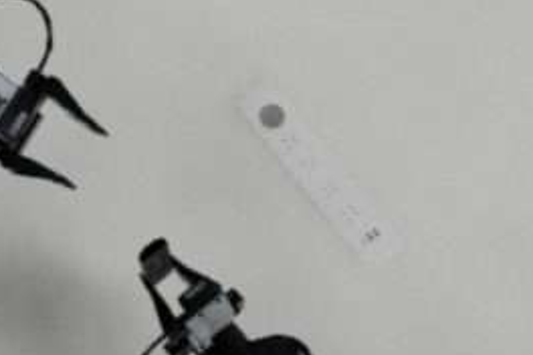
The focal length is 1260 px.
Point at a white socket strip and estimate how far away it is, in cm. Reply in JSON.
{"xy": [358, 212], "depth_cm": 166.6}
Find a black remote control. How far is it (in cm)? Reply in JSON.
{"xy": [150, 265], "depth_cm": 136.4}
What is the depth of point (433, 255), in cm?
166.3
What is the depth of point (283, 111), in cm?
168.8
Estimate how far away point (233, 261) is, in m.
1.648
